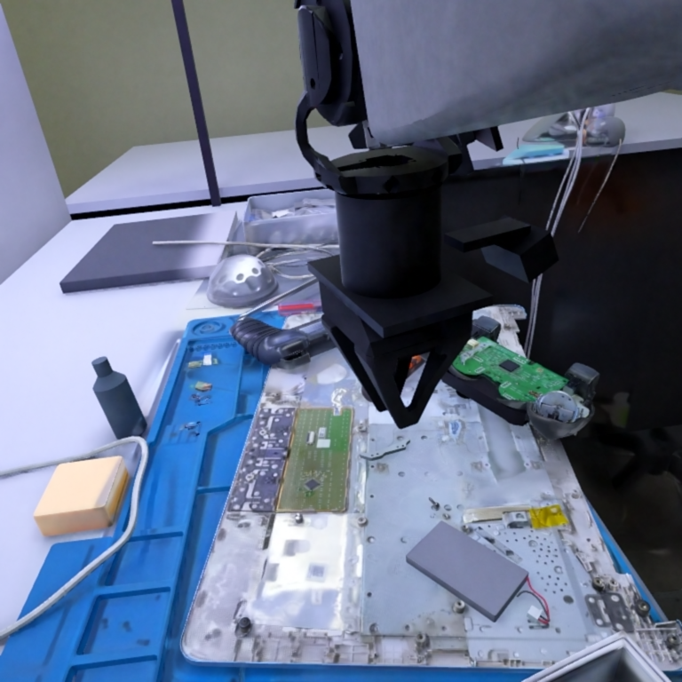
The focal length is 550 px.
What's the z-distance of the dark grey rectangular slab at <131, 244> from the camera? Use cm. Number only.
83.2
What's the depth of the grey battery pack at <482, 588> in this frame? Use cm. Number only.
28.7
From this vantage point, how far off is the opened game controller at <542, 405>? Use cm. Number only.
36.6
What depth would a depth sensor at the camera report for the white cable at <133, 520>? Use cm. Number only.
34.0
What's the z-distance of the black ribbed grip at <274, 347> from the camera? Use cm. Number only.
50.0
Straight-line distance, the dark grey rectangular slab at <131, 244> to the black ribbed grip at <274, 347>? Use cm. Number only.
44.4
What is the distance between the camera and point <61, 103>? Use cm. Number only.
152.0
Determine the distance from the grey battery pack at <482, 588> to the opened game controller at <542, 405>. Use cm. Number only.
13.0
